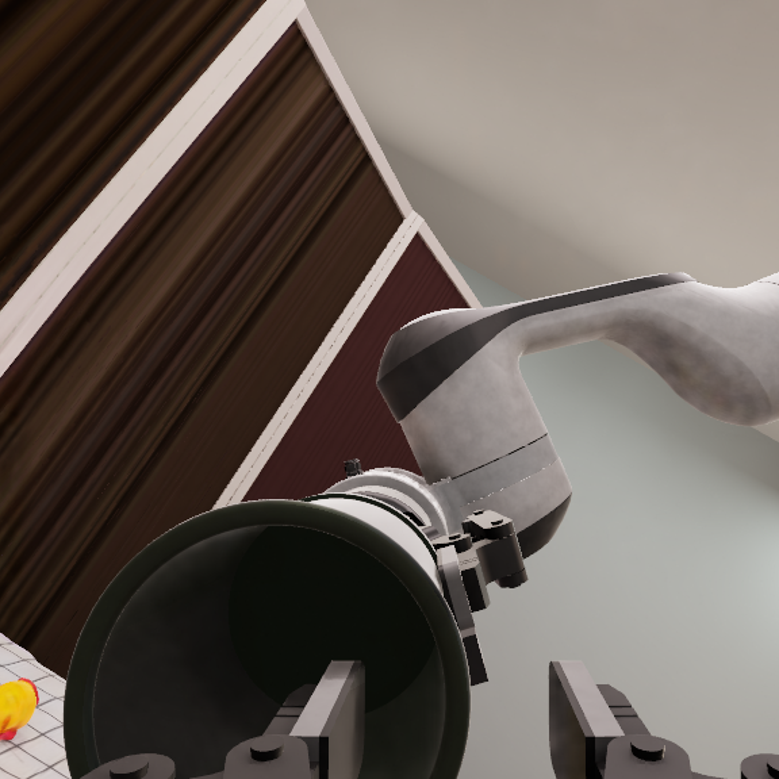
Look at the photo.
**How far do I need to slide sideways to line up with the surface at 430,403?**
1.7 cm to the left

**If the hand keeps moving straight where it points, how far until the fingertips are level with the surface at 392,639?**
9.8 cm

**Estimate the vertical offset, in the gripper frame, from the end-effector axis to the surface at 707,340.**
12.2 cm up

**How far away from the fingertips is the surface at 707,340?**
39.4 cm

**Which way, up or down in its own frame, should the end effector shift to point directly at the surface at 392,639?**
down

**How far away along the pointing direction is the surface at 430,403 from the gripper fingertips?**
29.0 cm

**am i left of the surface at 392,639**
no

